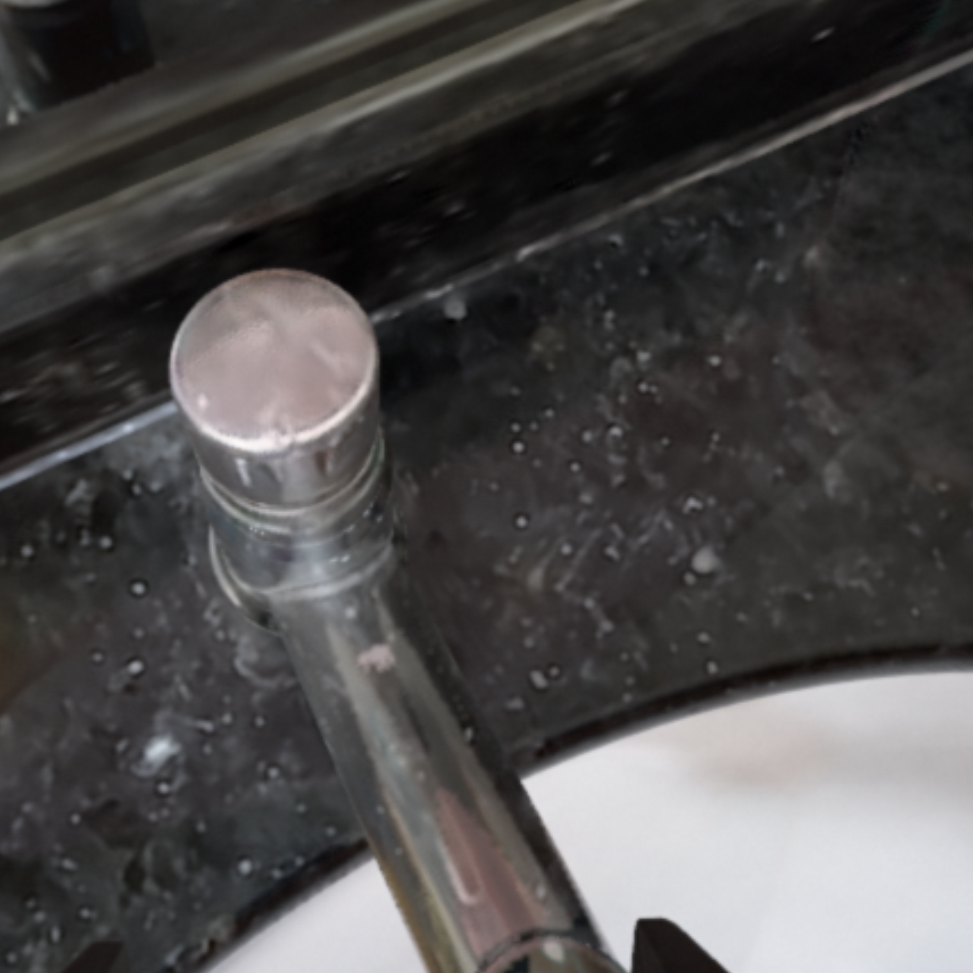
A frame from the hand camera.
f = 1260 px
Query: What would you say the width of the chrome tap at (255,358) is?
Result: 3.0 cm
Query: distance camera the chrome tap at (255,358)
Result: 18.4 cm
